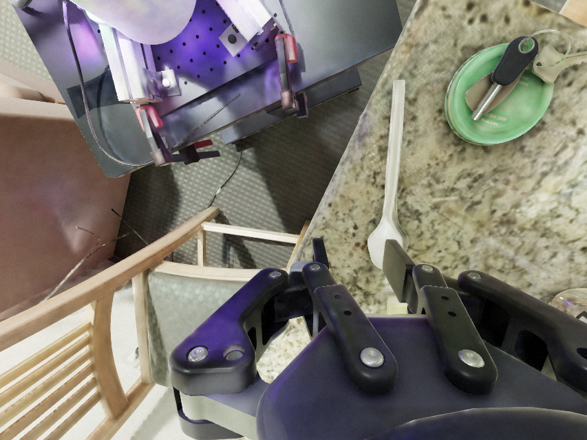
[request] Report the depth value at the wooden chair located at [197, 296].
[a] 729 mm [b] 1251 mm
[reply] a
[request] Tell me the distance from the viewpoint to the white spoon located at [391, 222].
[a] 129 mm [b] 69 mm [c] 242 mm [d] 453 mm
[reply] c
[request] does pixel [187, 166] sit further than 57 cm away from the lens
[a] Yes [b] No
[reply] a
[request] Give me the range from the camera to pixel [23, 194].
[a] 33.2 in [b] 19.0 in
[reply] a
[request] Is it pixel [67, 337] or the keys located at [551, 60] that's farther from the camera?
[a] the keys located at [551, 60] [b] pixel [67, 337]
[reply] b
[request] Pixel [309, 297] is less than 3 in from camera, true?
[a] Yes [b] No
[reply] b
